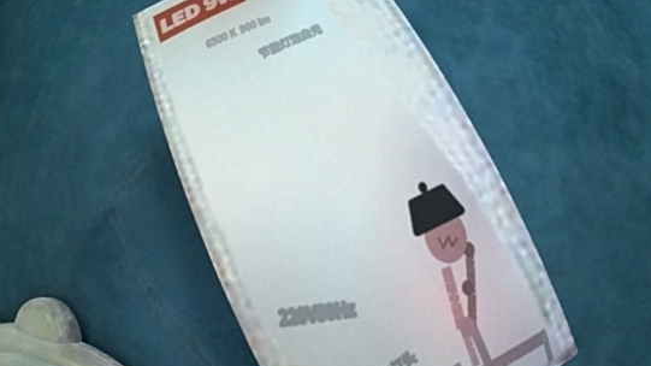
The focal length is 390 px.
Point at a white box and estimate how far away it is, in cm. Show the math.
Position in the image: (366, 231)
Opposite edges: (213, 263), (476, 131)
Size in pixels = √((476 − 213)² + (263 − 131)²) = 294 px
Actual size ≈ 10.3 cm
Depth = focal length × actual size / size in pixels = 390 × 10.3 / 294 = 13.7 cm
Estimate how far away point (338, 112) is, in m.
0.135
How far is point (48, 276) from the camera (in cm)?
21.1
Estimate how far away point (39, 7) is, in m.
0.257
